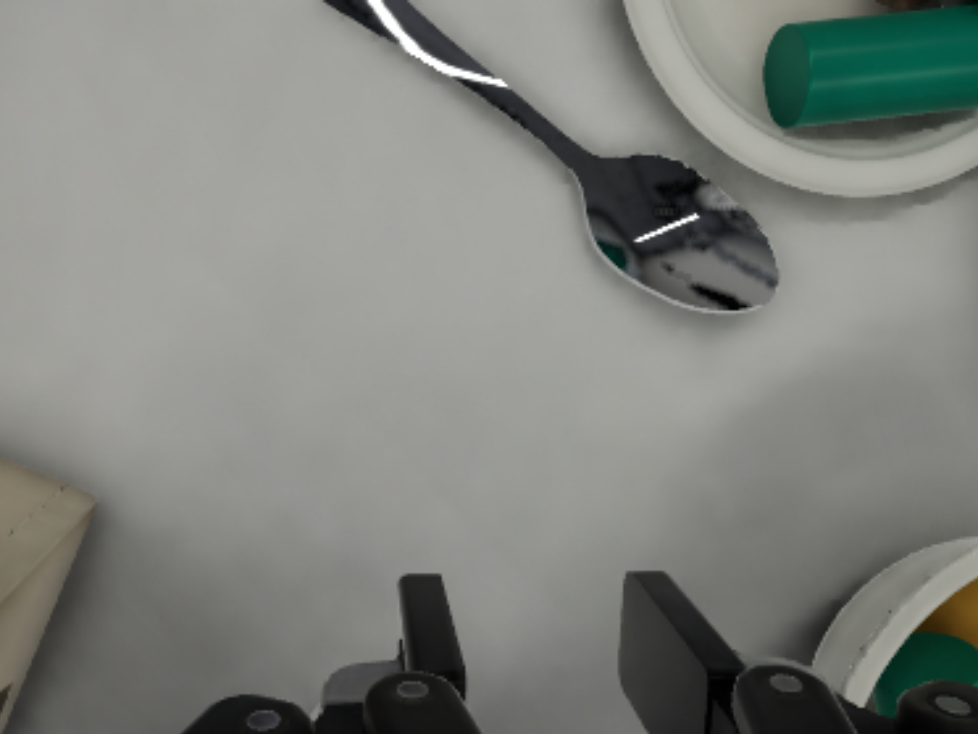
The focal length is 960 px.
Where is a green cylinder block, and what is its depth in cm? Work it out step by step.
Position in the image: (960, 46)
Opposite edges: (884, 13), (895, 115)
Size in pixels = sqrt((895 - 884)^2 + (115 - 13)^2) = 103 px
True size: about 2.8 cm
Depth = focal length * true size / size in pixels = 960 * 2.8 / 103 = 26.1 cm
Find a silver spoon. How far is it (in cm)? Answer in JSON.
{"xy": [679, 253], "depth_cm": 29.2}
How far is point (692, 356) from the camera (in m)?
0.303
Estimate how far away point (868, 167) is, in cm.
28.3
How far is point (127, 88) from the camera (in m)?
0.281
